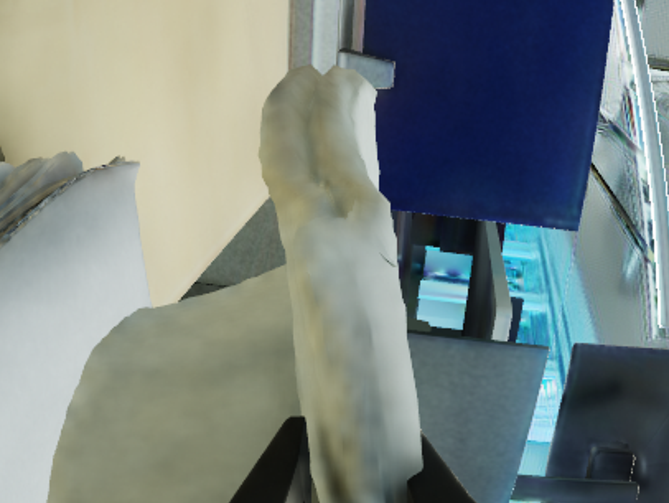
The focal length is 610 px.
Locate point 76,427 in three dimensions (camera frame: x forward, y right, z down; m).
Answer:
(0.147, -0.069, 0.046)

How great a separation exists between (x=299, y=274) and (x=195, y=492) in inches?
3.19

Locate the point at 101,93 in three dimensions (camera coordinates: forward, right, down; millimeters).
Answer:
(342, -142, -95)

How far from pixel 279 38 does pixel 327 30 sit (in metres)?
0.06

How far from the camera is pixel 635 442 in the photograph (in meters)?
1.26

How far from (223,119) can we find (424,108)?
0.30 m

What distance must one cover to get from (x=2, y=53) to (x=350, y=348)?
0.26m

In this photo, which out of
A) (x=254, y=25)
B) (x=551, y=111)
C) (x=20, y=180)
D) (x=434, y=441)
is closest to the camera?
(x=20, y=180)

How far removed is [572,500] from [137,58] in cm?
125.3

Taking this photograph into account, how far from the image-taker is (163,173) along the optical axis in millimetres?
445

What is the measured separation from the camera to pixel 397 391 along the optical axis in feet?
0.24

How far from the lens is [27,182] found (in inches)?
9.38

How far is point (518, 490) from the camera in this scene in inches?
48.13

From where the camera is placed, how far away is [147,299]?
28.9 centimetres

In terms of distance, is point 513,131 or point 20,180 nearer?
point 20,180

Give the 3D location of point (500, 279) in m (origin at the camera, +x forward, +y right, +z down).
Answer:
(1.127, 0.314, 0.053)

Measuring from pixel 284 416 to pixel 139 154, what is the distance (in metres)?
0.30

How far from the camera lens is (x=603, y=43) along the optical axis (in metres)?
0.66

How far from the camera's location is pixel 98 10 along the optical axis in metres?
0.32

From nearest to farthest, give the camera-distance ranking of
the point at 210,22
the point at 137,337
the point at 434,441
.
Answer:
the point at 137,337 < the point at 210,22 < the point at 434,441

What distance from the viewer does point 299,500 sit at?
0.08 metres

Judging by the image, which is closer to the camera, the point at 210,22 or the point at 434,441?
the point at 210,22

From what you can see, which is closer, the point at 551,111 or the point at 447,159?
the point at 551,111
